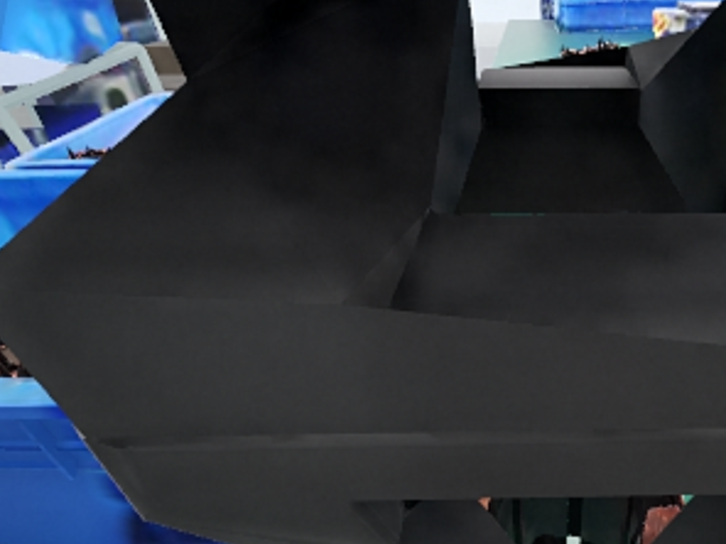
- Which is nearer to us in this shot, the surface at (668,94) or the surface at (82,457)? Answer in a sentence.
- That's the surface at (668,94).
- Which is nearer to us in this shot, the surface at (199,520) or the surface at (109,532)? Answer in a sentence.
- That's the surface at (199,520).
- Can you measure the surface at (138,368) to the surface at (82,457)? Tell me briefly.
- ~41.5 cm
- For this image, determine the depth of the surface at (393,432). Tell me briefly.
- Estimated at 3.1 cm.
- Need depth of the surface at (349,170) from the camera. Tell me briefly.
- Maybe 4.6 cm.
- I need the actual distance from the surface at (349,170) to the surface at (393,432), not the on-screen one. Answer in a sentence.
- They're about 2.2 cm apart.
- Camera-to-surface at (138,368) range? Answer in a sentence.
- The camera is 3.3 cm from the surface at (138,368).
